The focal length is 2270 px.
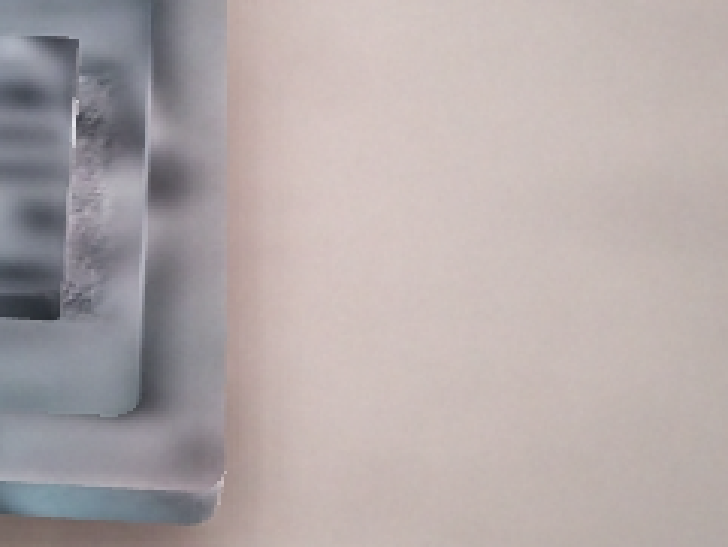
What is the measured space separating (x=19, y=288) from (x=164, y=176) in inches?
0.93

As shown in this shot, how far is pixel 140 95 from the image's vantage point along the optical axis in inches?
10.26

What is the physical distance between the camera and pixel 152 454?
225 millimetres

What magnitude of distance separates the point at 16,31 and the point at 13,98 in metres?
0.02

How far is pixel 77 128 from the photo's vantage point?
25.6cm

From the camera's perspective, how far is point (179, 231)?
0.802 feet

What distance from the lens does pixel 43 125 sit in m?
0.25

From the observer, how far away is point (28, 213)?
0.24m

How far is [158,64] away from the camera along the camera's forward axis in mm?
260

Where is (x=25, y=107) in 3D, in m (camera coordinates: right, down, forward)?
(-0.038, -0.018, 0.250)

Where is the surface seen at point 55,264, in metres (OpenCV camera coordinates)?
(-0.032, -0.001, 0.237)

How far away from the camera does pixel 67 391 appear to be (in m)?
0.23

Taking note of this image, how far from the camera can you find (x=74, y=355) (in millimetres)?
236

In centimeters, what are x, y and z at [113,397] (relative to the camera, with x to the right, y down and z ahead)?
(-2.6, 1.3, 23.3)
